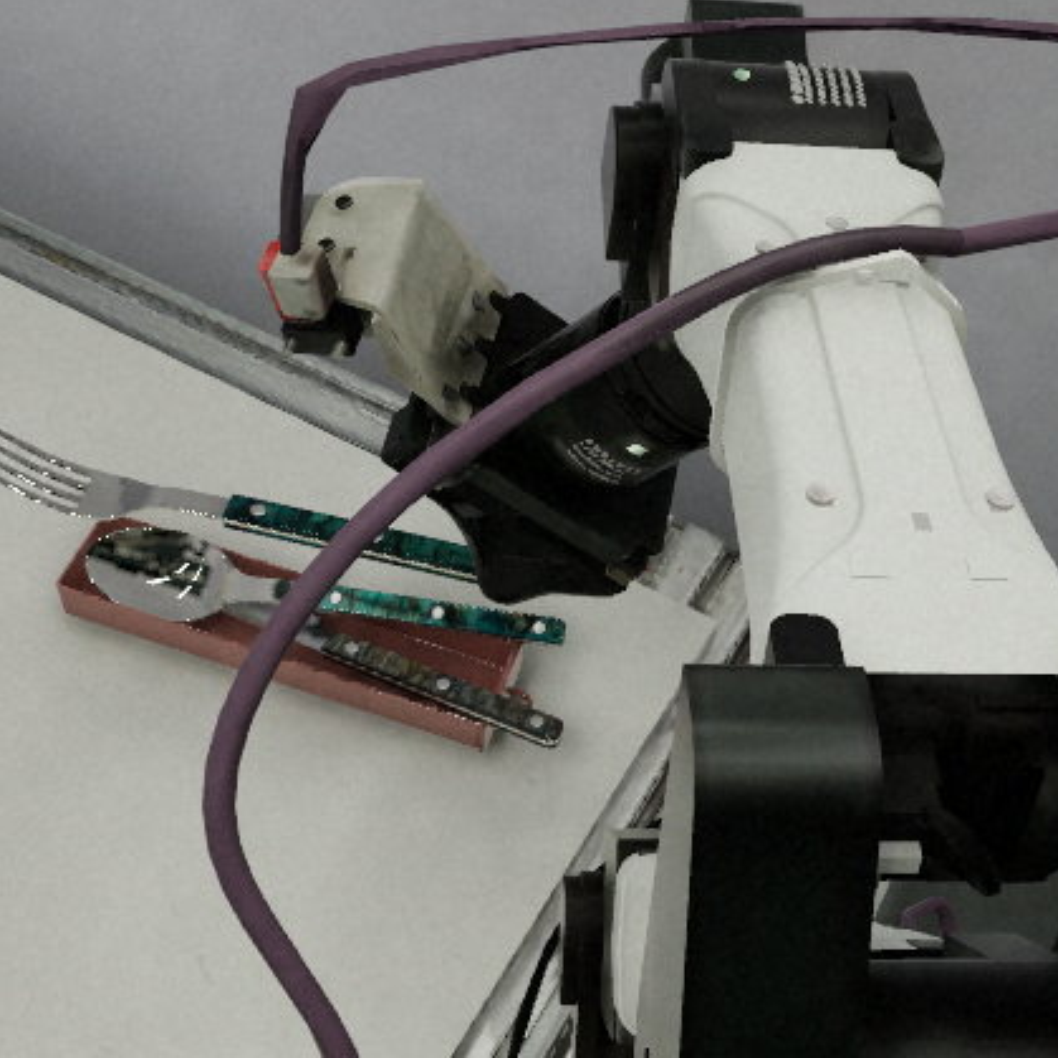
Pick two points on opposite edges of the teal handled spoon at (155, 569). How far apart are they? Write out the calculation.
Physical size ≈ 7.3 cm
Endpoints: (91, 548), (249, 600)
Size in pixels = sqrt((249 - 91)^2 + (600 - 548)^2) = 166 px
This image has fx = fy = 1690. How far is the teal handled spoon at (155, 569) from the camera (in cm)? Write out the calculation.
Distance from the camera = focal length * physical size / size in pixels = 1690 * 7.3 / 166 = 74.3 cm
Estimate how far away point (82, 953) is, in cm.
67.1
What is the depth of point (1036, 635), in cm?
28.3
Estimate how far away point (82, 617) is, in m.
0.76
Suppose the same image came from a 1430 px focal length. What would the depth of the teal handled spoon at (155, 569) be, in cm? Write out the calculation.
Distance from the camera = focal length * physical size / size in pixels = 1430 * 7.3 / 166 = 62.9 cm
